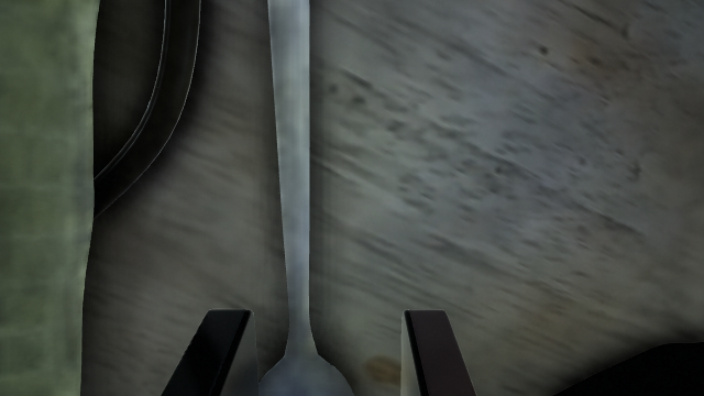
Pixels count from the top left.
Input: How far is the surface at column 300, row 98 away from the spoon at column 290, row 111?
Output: Approximately 0.3 cm
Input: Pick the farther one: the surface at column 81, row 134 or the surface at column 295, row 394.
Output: The surface at column 295, row 394
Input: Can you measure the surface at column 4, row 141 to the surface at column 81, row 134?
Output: Approximately 1.2 cm
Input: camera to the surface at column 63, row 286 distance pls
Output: Approximately 9.8 cm
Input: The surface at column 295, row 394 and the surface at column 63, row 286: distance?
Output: Approximately 5.9 cm
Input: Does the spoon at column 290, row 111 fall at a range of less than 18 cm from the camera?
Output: Yep
